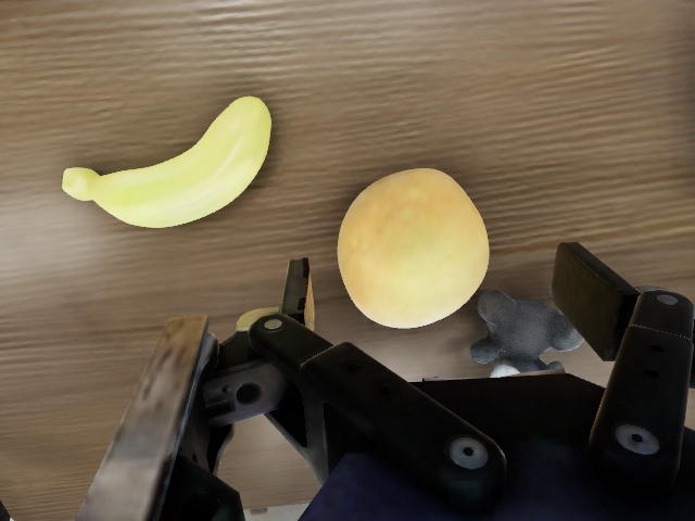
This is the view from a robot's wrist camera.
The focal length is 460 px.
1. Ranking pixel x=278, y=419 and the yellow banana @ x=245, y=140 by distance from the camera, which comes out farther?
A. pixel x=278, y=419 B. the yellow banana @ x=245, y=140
B. the yellow banana @ x=245, y=140
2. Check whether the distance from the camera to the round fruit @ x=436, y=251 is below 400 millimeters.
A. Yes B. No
A. Yes
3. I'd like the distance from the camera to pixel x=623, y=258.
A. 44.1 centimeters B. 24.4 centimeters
B. 24.4 centimeters
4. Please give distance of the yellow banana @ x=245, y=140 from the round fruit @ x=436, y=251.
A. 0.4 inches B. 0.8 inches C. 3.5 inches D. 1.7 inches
C. 3.5 inches
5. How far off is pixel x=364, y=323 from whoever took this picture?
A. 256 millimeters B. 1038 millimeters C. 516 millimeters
A. 256 millimeters
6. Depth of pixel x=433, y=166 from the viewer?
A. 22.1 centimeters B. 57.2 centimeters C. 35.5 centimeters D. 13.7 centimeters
A. 22.1 centimeters
